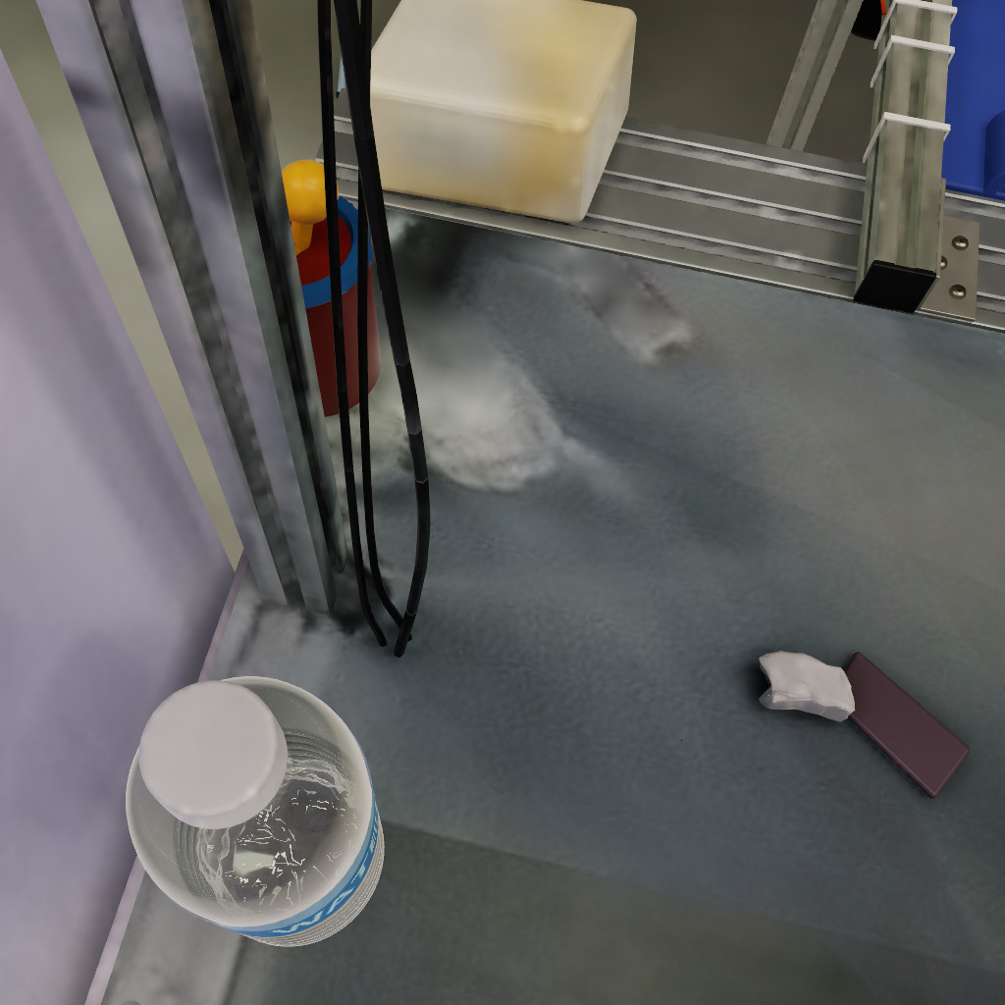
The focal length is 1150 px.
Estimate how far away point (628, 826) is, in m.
0.454
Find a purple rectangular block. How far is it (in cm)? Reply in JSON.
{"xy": [909, 728], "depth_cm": 47.2}
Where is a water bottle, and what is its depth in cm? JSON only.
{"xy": [238, 820], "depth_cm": 25.6}
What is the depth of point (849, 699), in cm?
46.0
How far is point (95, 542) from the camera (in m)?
0.390
